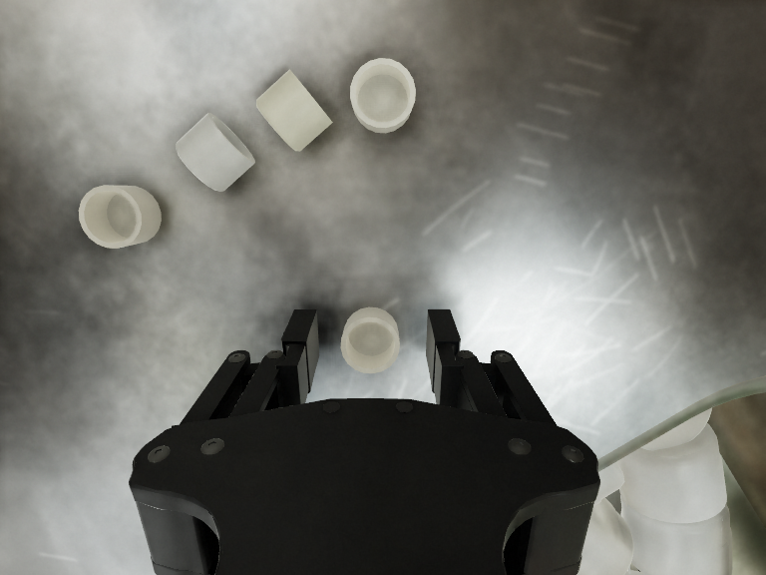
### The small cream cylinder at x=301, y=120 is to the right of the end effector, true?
nope

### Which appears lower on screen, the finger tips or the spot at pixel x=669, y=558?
the spot at pixel x=669, y=558

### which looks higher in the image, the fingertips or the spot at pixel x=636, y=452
the fingertips

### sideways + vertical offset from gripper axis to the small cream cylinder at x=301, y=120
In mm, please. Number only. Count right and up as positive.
(-20, +67)

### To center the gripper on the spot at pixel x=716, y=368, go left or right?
right

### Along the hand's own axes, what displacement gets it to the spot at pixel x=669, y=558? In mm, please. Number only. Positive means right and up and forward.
(+158, -158, +39)

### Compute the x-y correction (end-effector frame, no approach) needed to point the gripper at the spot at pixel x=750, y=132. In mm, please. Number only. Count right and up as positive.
(+120, +62)

